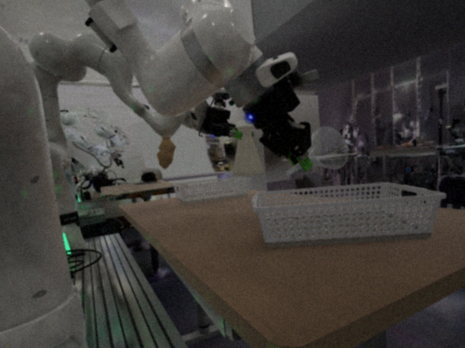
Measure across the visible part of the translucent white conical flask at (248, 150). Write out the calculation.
Physical size: about 15.4 cm
Edge pixels: (248, 126), (248, 176)
Size in pixels = 176 - 126 = 50 px
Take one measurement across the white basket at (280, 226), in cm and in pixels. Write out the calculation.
Physical size: about 28.0 cm
Edge pixels: (259, 219), (438, 208)
Size in pixels = sqrt((438 - 259)^2 + (219 - 208)^2) = 179 px
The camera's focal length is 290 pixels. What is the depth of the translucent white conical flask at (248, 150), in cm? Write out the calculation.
Distance = focal length * physical size / size in pixels = 290 * 15.4 / 50 = 89.3 cm
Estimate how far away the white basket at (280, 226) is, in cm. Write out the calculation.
Distance = focal length * physical size / size in pixels = 290 * 28.0 / 179 = 45.4 cm
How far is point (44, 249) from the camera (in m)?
0.264
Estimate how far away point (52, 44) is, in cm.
83.7
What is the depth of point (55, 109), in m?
0.942
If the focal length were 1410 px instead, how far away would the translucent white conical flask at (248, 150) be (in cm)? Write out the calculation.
Distance = focal length * physical size / size in pixels = 1410 * 15.4 / 50 = 434.3 cm
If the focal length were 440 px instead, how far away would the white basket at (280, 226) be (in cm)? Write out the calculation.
Distance = focal length * physical size / size in pixels = 440 * 28.0 / 179 = 68.8 cm
